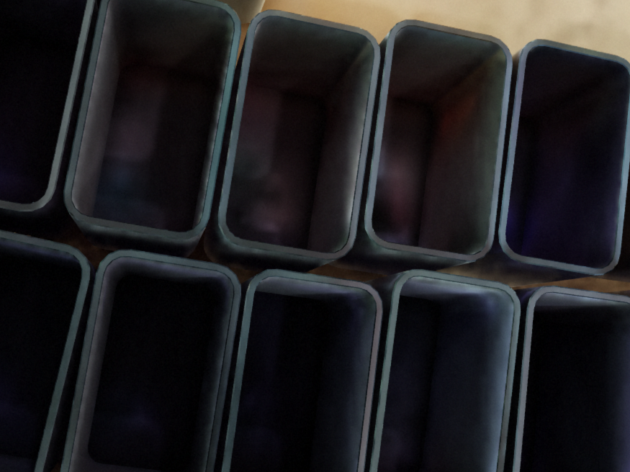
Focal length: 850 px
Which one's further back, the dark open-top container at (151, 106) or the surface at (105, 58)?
the dark open-top container at (151, 106)
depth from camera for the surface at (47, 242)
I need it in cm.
17.5 cm
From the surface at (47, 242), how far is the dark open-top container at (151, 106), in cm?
6.9 cm
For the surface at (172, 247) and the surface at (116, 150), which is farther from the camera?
the surface at (116, 150)
